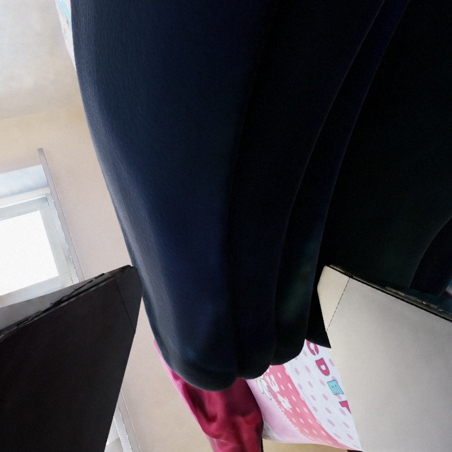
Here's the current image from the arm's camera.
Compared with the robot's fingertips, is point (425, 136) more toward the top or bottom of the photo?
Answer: top
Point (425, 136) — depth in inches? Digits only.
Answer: 4.1
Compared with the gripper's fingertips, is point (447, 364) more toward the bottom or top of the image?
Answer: bottom
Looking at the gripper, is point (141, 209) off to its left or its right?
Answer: left
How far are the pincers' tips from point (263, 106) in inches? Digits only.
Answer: 1.7
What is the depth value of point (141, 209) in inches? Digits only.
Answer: 4.3
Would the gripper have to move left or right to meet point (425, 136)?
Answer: right
